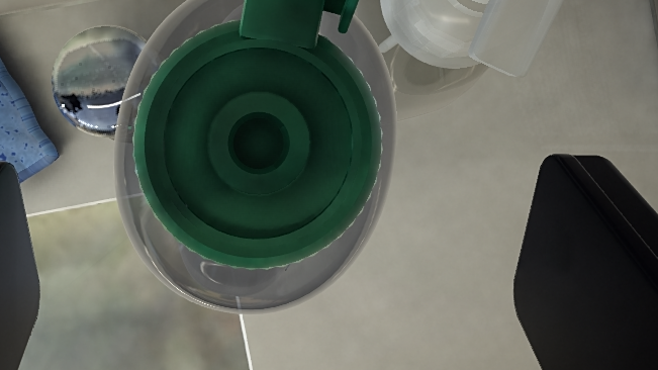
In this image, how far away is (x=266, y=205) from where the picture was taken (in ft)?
0.27

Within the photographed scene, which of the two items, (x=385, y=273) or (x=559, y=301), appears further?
(x=385, y=273)

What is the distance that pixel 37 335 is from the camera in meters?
0.45

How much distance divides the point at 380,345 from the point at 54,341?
26.1 cm

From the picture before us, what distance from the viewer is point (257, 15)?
0.08 meters

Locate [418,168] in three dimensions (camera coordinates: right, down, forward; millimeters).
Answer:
(39, -8, 307)

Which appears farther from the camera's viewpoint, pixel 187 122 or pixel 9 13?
pixel 9 13

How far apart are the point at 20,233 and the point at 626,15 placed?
0.997 feet

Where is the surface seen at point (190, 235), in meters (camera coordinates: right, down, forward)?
(-0.017, 0.006, 0.081)

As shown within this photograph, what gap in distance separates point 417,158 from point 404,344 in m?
0.08

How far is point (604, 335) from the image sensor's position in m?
0.07

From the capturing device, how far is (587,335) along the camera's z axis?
68mm

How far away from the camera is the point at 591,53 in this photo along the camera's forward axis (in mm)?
314

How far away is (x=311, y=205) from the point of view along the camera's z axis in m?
0.08

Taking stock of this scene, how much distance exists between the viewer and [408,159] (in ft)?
1.00

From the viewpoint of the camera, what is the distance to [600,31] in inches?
12.35

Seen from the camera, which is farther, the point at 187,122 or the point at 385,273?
the point at 385,273

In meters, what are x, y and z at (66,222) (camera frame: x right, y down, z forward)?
(-0.181, 0.026, 0.450)

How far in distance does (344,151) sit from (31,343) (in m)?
0.44

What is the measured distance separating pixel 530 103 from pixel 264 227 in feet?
0.83
